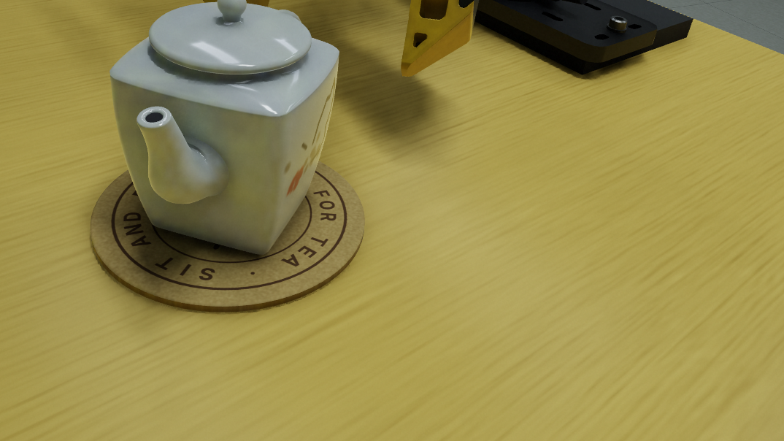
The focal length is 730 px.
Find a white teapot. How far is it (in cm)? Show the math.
Location: (248, 144)
Edges: (121, 144), (322, 146)
Apparent size = √((322 − 121)² + (146 − 144)²) = 201 px
True size ≈ 6.7 cm
Depth = focal length × true size / apparent size = 730 × 6.7 / 201 = 24.3 cm
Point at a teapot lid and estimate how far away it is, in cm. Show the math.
Location: (231, 22)
Edges: (149, 31), (309, 31)
Apparent size = 309 − 149 = 160 px
True size ≈ 5.0 cm
Depth = focal length × true size / apparent size = 730 × 5.0 / 160 = 22.8 cm
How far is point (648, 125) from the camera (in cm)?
38.5
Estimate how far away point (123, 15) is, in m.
0.42
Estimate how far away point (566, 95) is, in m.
0.40
